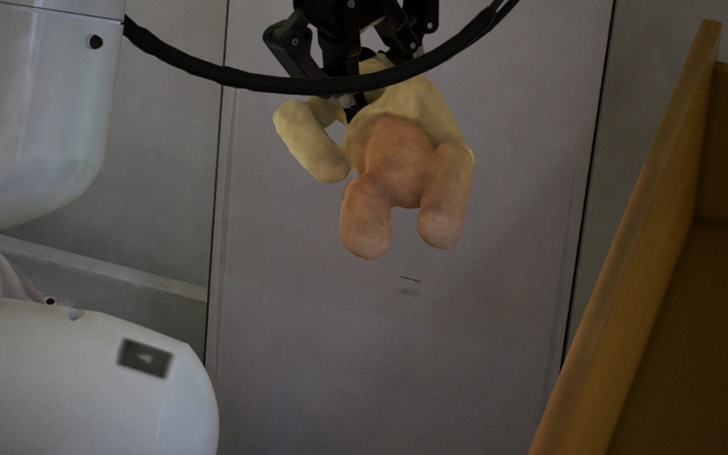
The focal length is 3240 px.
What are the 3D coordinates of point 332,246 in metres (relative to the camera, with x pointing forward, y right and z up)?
(2.933, -0.029, -0.017)

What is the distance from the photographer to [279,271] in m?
2.966

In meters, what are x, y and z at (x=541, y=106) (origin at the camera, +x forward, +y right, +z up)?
(2.776, 0.153, 0.104)

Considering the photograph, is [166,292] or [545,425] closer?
[545,425]

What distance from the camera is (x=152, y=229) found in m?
3.157

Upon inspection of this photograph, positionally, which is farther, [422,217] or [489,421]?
[489,421]

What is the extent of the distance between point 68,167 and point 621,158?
1.435 meters

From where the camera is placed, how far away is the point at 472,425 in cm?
298.6

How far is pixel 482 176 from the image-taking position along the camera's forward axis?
9.307ft

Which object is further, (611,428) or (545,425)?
(611,428)

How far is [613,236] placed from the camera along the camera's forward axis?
2.967 meters

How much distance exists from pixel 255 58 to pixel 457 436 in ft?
1.366

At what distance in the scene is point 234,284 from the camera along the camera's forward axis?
2.989 meters

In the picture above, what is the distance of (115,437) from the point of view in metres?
1.504

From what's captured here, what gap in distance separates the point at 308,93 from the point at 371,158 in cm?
12.6

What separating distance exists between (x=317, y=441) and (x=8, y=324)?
60.78 inches

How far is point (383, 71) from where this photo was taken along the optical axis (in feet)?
6.654
